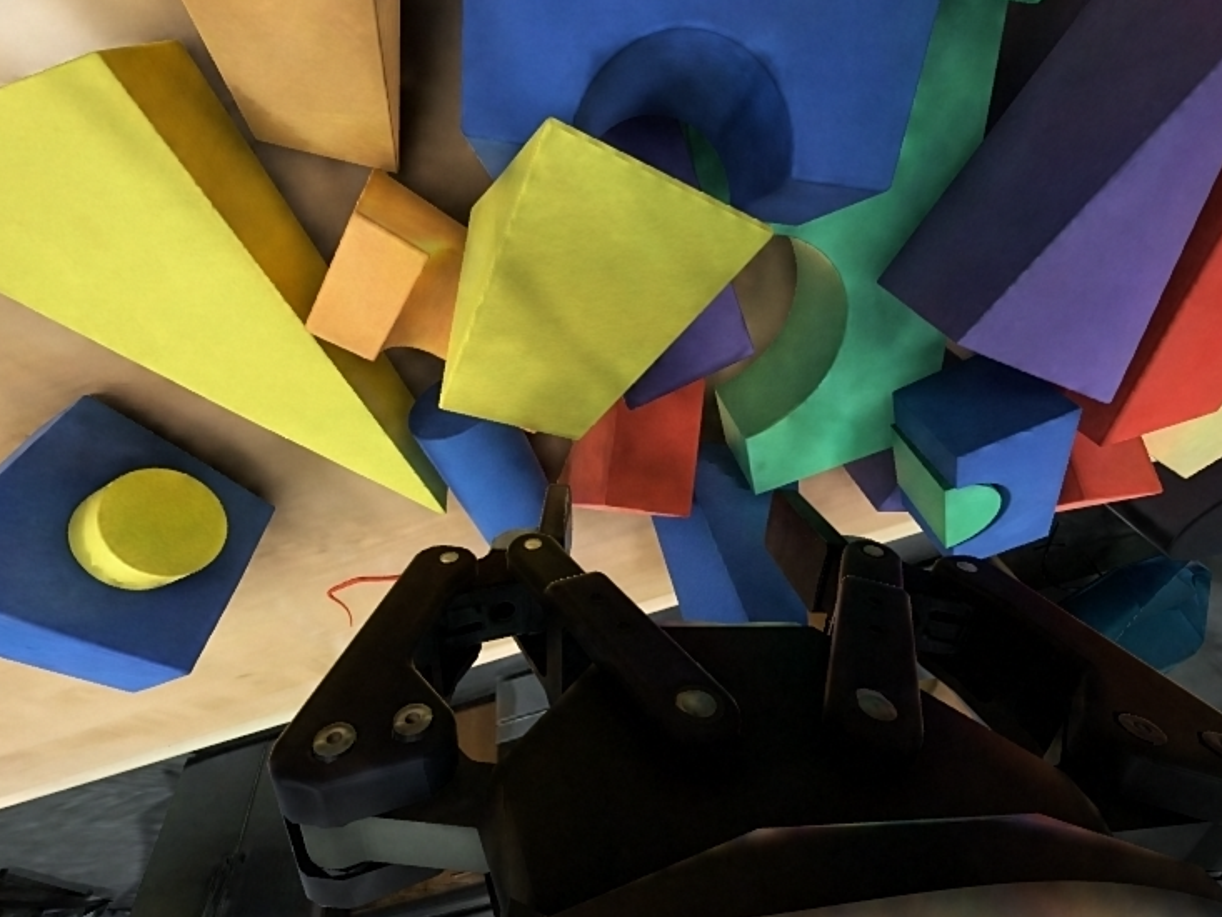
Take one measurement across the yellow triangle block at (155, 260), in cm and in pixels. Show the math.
Real size ~ 6.9 cm
Edge pixels: (110, 349), (229, 116)
Apparent size = sqrt((229 - 110)**2 + (349 - 116)**2) = 262 px
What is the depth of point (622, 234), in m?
0.076
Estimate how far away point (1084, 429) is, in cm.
17.2
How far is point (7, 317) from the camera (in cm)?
15.9
